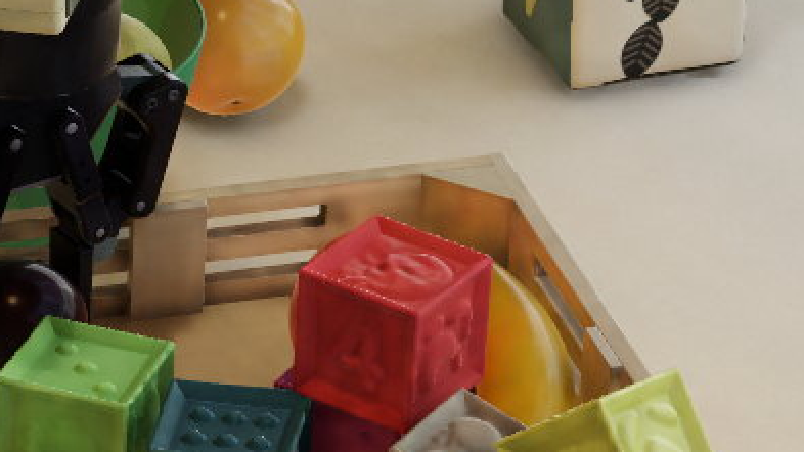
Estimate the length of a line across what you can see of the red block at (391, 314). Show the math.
Real size ≈ 8.0 cm
Opposite edges: (383, 427), (399, 223)
Apparent size = √((399 - 383)² + (427 - 223)²) = 205 px
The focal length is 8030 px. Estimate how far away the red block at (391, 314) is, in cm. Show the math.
Distance = focal length × real size / apparent size = 8030 × 8.0 / 205 = 313.4 cm
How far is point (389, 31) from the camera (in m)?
3.40
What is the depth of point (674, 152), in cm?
332.2
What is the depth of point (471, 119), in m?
3.33
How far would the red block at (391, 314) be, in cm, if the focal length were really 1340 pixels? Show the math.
Distance = focal length × real size / apparent size = 1340 × 8.0 / 205 = 52.3 cm
